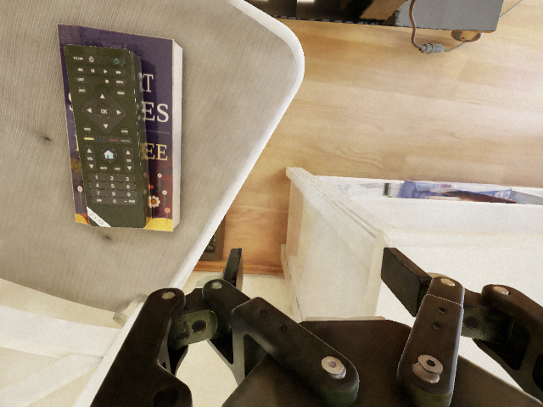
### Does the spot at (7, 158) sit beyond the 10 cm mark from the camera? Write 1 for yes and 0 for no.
1

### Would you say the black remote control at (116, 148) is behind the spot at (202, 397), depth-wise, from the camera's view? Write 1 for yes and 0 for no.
0

